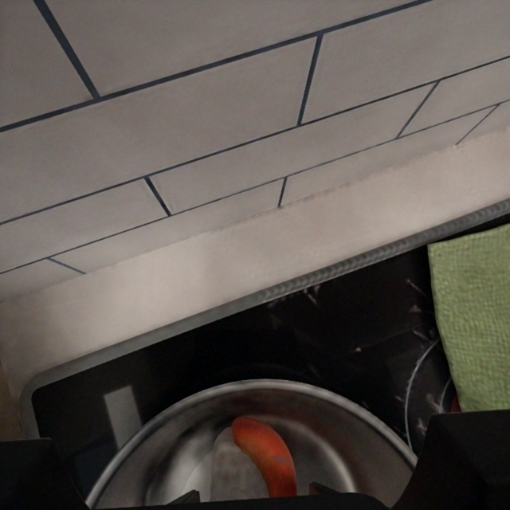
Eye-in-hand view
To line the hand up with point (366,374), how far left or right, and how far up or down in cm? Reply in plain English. That's 5.1cm right and 2.7cm up.
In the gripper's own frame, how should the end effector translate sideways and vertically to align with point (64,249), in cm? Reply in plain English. You'd move 7.1cm left and 8.7cm up.
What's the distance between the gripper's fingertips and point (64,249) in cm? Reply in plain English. Something like 11.7cm.
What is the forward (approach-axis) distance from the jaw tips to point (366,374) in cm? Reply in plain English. Looks like 3.6cm.
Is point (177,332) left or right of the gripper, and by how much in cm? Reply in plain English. Probably 3.3cm left.
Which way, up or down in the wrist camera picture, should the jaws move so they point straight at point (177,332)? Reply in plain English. Up, in the camera frame.
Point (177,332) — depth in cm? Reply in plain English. Maybe 17.3cm.
